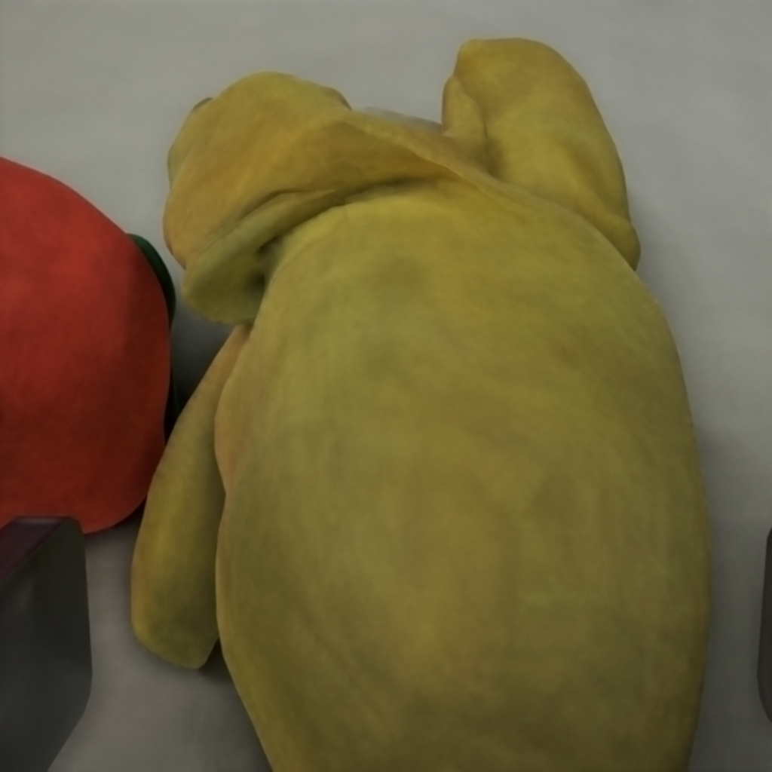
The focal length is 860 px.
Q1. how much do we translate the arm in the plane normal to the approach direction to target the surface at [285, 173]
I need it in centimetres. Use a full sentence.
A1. Relative to where the gripper currently aims, the surface at [285, 173] lies 1.6 centimetres left and 4.7 centimetres up.

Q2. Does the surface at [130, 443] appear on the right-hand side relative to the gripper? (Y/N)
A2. N

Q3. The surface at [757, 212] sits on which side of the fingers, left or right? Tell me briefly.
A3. Measured against the claw, the surface at [757, 212] lies right.

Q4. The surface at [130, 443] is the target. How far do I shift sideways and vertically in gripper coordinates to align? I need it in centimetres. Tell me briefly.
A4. The gripper should go 4.0 centimetres left and 1.1 centimetres up.

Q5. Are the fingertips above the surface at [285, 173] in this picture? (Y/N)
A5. N.

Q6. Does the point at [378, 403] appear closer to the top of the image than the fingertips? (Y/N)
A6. Y.

